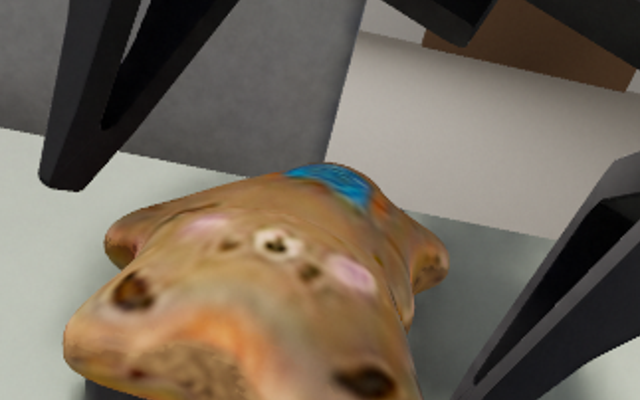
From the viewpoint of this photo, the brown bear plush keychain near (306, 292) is 0.13 metres away.
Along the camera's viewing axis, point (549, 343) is 0.11 metres out.
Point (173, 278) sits 0.13 metres from the camera.
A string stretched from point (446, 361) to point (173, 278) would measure 0.09 metres.
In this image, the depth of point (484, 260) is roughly 0.23 metres.
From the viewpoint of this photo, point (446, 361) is 0.18 metres away.
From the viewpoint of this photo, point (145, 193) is 0.22 metres away.
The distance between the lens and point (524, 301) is 0.14 metres.
